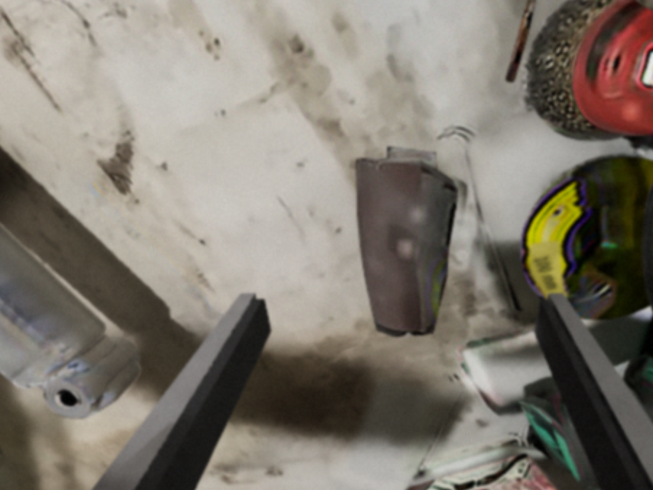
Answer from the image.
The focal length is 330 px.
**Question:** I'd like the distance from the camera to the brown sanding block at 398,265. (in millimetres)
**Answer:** 182

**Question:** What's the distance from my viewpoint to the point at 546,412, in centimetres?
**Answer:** 18.6

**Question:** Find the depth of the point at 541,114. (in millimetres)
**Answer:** 136

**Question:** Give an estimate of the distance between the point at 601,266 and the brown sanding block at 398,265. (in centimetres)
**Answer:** 10.8

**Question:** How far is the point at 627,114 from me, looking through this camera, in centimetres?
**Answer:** 9.5

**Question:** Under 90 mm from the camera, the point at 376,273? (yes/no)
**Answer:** no

